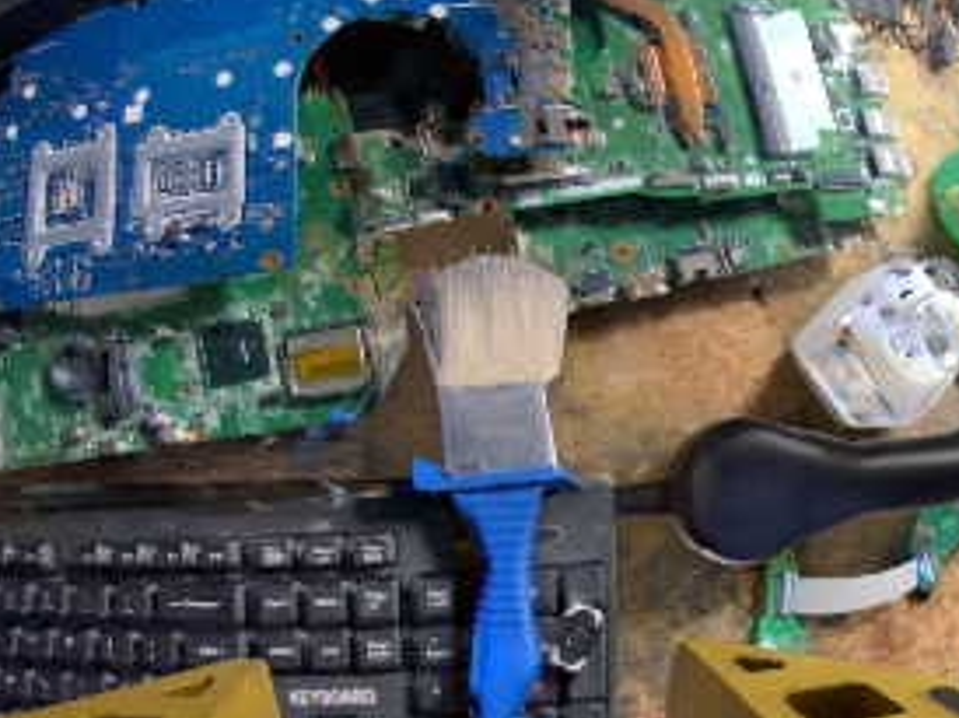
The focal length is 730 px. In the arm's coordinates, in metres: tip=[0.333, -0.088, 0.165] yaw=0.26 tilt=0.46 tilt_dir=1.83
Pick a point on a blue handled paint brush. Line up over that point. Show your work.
Blue handled paint brush: pixel (488, 453)
Spot straight below the gripper: (461, 536)
Offset right in the picture ≈ 0.010 m
Offset up in the picture ≈ 0.031 m
Picture right, in the arm's axes = (cos(yaw), sin(yaw)) = (cos(0.26), sin(0.26)) = (0.966, 0.257)
Picture up, in the arm's axes = (-sin(yaw), cos(yaw)) = (-0.257, 0.966)
Move = offset right × picture right + offset up × picture up = 0.010 × (0.966, 0.257) + 0.031 × (-0.257, 0.966) = (0.002, 0.033) m
New position = tip + move = (0.333, -0.088) + (0.002, 0.033) = (0.335, -0.055) m
Distance to move = √(0.002² + 0.033²) = 0.033 m
Lined up before moving (within 0.02 m)? 0.033 ≥ 0.02, so no
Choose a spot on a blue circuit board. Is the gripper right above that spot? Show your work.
Blue circuit board: pixel (152, 145)
Spot straight below the gripper: (461, 536)
Offset right in the picture ≈ -0.118 m
Offset up in the picture ≈ 0.161 m
Picture right, in the arm's axes = (cos(yaw), sin(yaw)) = (cos(0.26), sin(0.26)) = (0.966, 0.257)
Picture up, in the arm's axes = (-sin(yaw), cos(yaw)) = (-0.257, 0.966)
Move = offset right × picture right + offset up × picture up = -0.118 × (0.966, 0.257) + 0.161 × (-0.257, 0.966) = (-0.155, 0.125) m
New position = tip + move = (0.333, -0.088) + (-0.155, 0.125) = (0.178, 0.037) m
Distance to move = √((-0.155)² + 0.125²) = 0.199 m
Lined up (within 0.02 m)? 0.199 ≥ 0.02, so no
